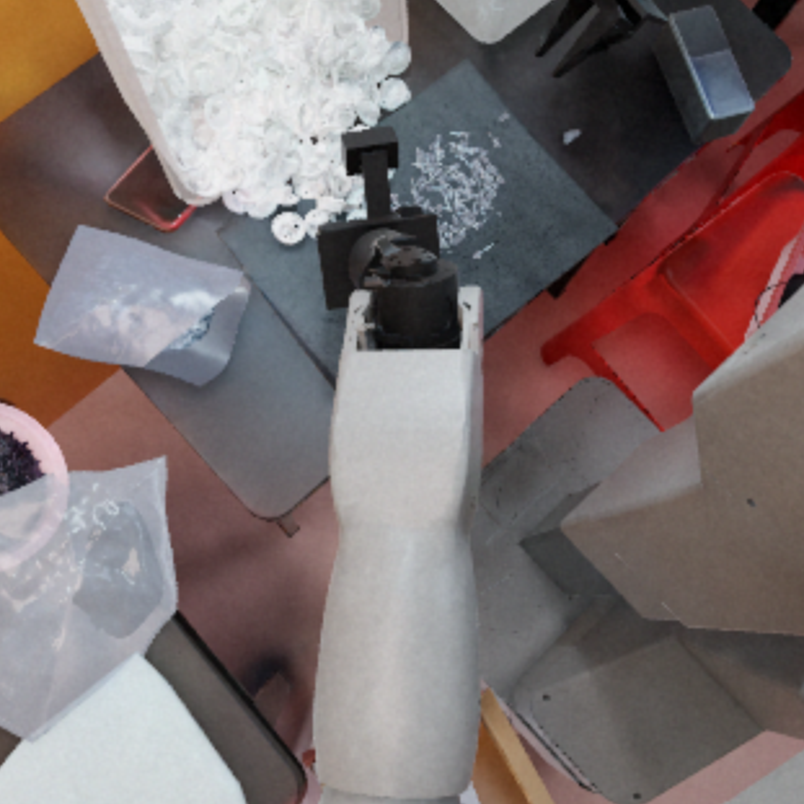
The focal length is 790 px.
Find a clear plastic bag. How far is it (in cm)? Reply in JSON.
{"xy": [96, 588], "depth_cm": 70.3}
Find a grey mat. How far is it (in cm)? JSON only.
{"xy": [528, 257], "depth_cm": 82.0}
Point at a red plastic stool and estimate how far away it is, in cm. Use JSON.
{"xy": [704, 311], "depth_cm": 115.2}
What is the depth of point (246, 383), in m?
0.786
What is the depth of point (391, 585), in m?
0.474
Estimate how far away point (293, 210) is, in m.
0.812
